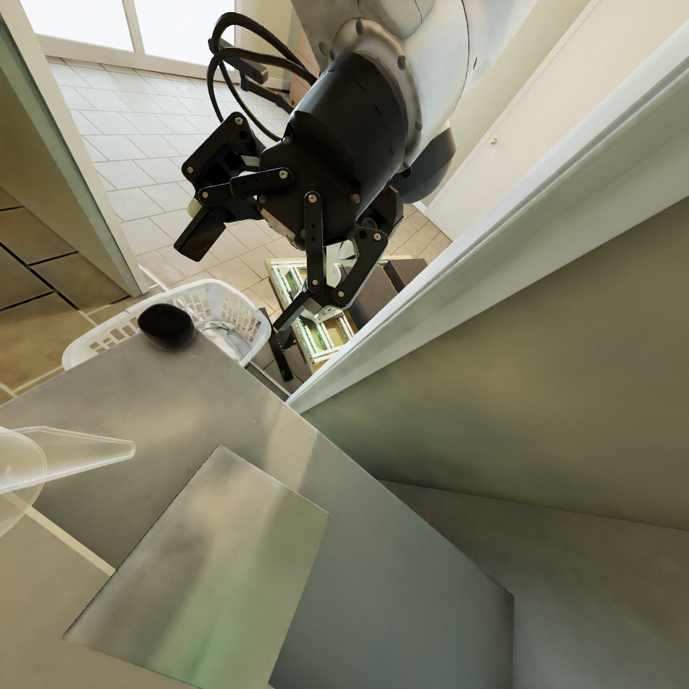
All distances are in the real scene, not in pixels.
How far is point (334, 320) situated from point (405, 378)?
2.242 ft

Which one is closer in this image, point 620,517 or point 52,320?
point 620,517

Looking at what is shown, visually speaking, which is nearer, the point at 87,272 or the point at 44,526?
the point at 44,526

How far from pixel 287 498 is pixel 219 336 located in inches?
42.61

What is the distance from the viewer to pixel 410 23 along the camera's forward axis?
0.11 meters

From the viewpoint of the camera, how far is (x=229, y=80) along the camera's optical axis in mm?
194

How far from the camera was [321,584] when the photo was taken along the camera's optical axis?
0.832 feet

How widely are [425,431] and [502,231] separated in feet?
1.26

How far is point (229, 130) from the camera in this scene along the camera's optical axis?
146mm

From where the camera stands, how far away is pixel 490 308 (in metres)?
0.22

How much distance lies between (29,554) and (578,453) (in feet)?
1.92

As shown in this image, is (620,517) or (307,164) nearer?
(307,164)

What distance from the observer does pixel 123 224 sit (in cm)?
114.0

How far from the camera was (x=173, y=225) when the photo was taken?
1.27 m

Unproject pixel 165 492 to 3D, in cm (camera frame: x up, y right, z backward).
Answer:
(-16.2, -19.6, -23.1)

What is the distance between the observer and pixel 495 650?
0.30m

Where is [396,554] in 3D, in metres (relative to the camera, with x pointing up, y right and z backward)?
(-0.301, 0.075, -0.302)

